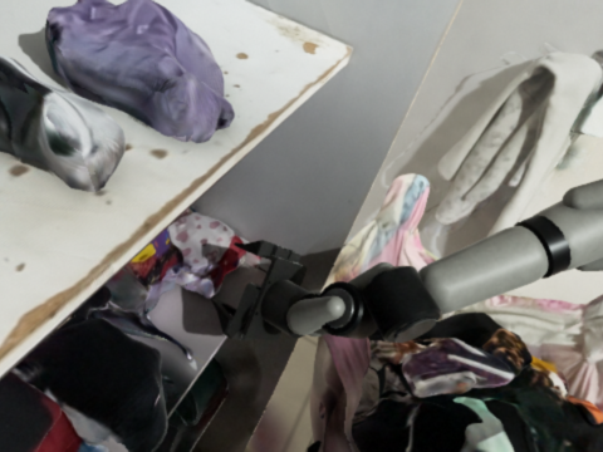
Query: Estimate the distance that separates the lilac crumpled garment near 150,43 and the small white block near 596,118. (in centimetres) Digits only.
Result: 120.6
Query: From where this photo was taken, how far away is the lilac crumpled garment near 150,43 (centimetres)? Digits only.
Result: 32.4
Query: At what distance from the camera does the purple garment near 460,376 appear (centimetres)? Digits only.
Result: 94.7
Query: How far does the purple garment near 460,376 sit from the greyish white hanging towel near 530,150 (centimetres)? Digits only.
Result: 62.4
Query: How distant is point 371,371 from point 148,435 (centimetres)? Digits only.
Result: 58.4
